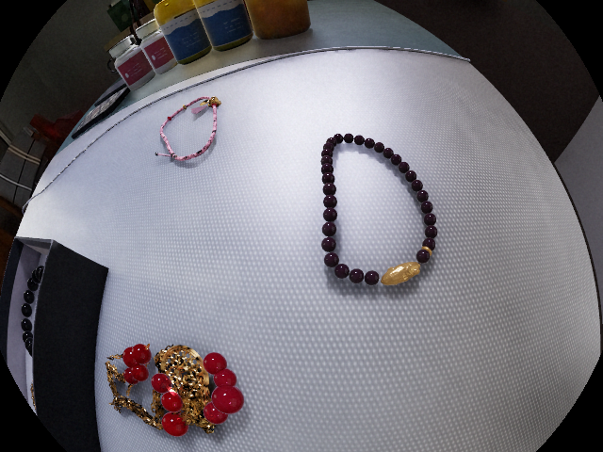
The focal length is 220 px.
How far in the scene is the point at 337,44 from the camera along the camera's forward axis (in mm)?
188

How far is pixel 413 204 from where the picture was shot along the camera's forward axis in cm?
9.0

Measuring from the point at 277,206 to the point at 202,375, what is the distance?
0.254 ft

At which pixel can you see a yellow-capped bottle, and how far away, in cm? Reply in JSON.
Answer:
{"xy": [189, 30], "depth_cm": 19.7}

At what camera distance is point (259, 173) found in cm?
11.1

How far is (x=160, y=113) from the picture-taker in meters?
0.176

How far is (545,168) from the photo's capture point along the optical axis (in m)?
0.085

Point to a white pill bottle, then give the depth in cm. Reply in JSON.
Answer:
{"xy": [126, 66], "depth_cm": 21.2}

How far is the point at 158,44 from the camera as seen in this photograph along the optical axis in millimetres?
211

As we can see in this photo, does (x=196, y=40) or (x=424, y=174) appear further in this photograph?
(x=196, y=40)

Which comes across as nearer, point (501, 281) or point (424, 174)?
point (501, 281)

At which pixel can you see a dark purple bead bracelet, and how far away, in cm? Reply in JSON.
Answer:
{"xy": [403, 275], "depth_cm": 7.2}

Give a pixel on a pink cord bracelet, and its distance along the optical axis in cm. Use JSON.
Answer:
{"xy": [214, 101], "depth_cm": 14.9}

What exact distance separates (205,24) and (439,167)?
0.326m

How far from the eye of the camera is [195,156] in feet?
0.401

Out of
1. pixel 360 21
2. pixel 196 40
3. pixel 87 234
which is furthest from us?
pixel 360 21

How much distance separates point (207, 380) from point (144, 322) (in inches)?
1.87

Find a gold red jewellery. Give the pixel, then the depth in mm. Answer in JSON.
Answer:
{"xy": [198, 411], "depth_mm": 58}

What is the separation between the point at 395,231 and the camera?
86mm

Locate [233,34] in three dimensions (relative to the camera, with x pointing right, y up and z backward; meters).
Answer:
(-0.091, 0.256, -0.213)

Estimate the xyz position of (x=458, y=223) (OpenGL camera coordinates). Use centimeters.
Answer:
(6.9, 0.1, -8.2)

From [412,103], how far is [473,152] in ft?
0.174
